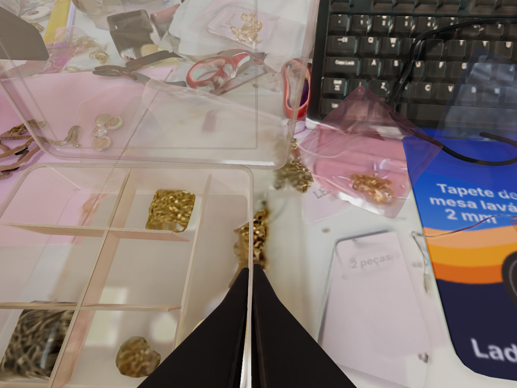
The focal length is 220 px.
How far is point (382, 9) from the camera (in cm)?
20.2
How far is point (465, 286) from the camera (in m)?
0.15
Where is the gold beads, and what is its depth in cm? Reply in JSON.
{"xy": [173, 212], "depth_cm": 14.5}
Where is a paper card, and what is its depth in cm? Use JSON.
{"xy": [356, 324], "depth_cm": 13.8}
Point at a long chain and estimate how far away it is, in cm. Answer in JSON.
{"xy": [6, 167], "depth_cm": 19.4}
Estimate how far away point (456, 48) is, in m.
0.20
